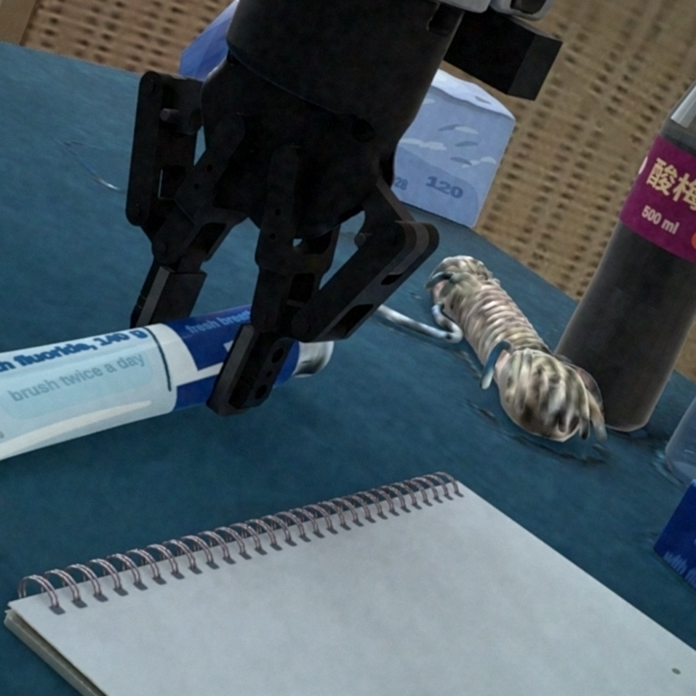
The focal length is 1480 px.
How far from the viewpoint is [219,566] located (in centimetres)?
46.2

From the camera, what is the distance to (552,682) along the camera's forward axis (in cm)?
48.8

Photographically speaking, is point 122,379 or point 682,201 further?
point 682,201

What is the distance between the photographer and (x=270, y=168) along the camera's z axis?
52.6cm

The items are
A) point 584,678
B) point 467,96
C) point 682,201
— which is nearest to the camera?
point 584,678

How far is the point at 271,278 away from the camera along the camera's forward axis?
0.538 m

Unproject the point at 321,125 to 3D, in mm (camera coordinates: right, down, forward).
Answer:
(-10, -79, 524)

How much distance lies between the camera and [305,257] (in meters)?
0.541

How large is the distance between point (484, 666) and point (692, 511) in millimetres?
200

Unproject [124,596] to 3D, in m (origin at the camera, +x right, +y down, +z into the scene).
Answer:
(-0.064, 0.071, 0.422)

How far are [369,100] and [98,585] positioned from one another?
0.192 meters

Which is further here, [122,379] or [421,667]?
[122,379]

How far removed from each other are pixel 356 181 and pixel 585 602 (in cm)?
18.1

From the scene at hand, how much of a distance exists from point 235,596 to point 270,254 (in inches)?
5.36

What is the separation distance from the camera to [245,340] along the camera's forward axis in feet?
1.793

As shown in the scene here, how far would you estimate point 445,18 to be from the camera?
513 mm

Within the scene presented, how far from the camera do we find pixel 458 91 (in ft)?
3.495
